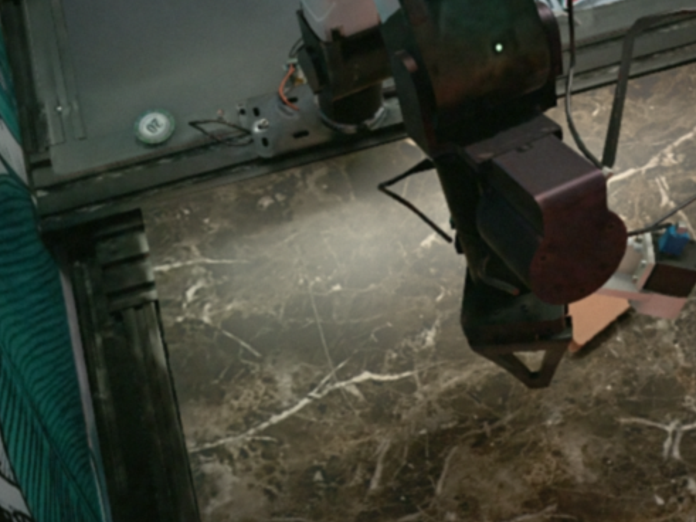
camera depth of pixel <308, 454>: 61.6 centimetres
pixel <304, 81> ↔ pixel <546, 43> distance: 40.2 centimetres
pixel <129, 275> depth from viewpoint: 69.8 centimetres
depth to pixel <136, 203>: 71.1 centimetres
pixel <175, 173> camera depth: 72.2 centimetres
how much farther pixel <304, 81> is than pixel <580, 216>: 39.5 centimetres
distance camera to pixel <546, 43>: 38.2 centimetres
